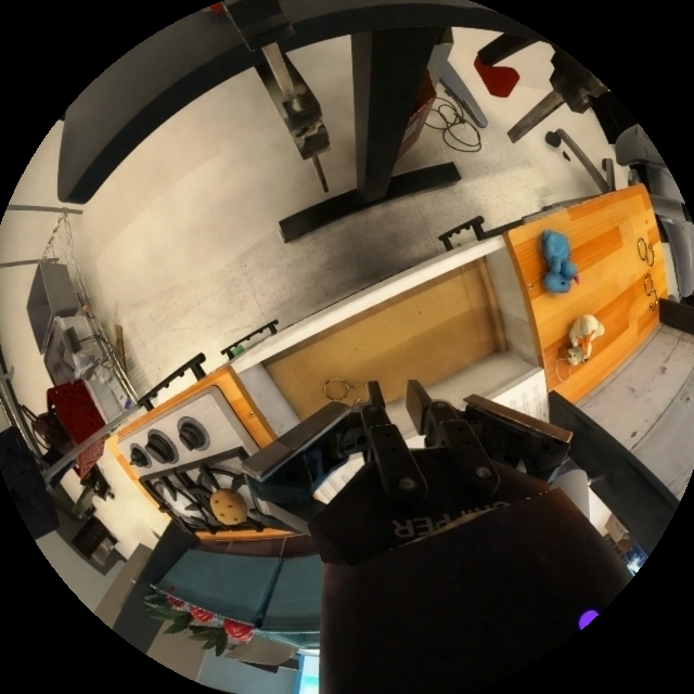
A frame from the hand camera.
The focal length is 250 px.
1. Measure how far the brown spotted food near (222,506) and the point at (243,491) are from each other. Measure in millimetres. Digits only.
38
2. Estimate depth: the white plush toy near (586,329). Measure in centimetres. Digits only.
19
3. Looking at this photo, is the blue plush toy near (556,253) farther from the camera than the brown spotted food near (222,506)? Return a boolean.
False
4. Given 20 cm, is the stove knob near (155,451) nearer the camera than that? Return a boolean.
False
